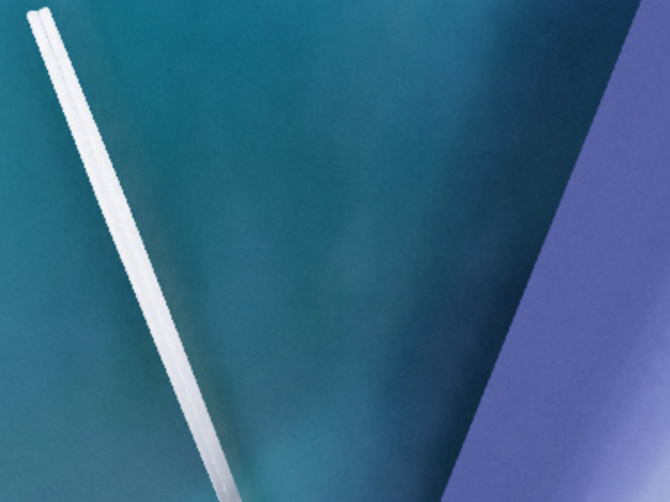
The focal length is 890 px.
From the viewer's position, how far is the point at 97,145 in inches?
2.91

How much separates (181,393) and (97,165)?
0.093 feet

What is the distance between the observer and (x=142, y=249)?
0.081 metres

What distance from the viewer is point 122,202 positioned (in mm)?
78

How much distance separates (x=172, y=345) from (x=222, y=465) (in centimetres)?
2.0

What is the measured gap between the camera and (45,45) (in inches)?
2.69

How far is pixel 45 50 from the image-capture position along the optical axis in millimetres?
68

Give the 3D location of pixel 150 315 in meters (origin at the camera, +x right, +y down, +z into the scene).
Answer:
(-0.018, 0.006, 0.086)

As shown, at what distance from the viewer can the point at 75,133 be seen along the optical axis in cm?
7.3

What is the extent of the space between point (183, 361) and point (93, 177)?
0.93 inches

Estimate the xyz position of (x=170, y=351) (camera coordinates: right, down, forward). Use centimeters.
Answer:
(-1.7, 1.0, 8.9)

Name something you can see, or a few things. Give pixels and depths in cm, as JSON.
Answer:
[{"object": "thin straight rod", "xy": [192, 413], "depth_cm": 9.5}]

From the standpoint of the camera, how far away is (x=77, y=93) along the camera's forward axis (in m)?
0.071

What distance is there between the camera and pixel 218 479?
10.2cm
